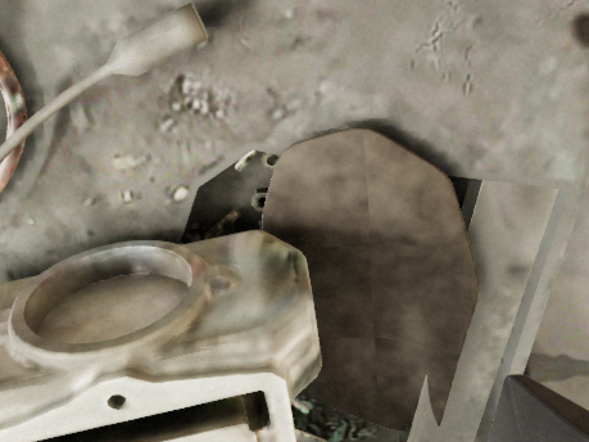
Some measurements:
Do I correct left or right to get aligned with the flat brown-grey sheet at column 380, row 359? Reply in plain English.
Looks like right.
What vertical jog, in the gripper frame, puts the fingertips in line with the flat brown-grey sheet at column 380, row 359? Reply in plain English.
Shift 0.131 m down.
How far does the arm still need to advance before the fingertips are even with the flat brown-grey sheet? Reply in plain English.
0.181 m ahead.
